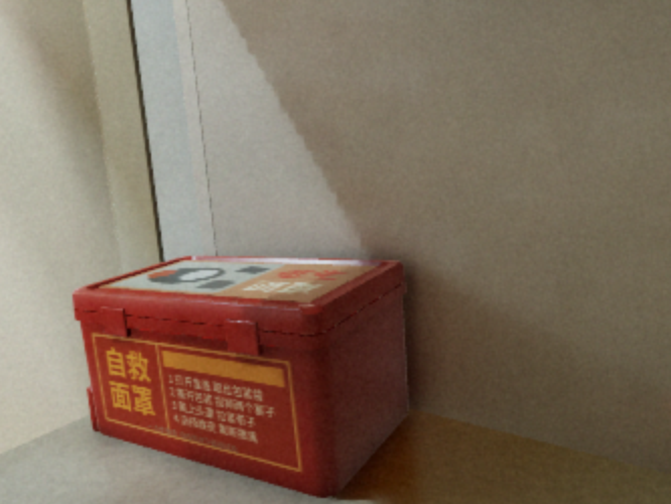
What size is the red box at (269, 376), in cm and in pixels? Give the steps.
Real span ≈ 21.1 cm
Endpoints: (88, 376), (406, 376)
Span in the image = 406 − 88 = 318 px
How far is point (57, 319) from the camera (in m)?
0.865
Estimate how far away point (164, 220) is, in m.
0.640
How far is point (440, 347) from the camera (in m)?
0.380
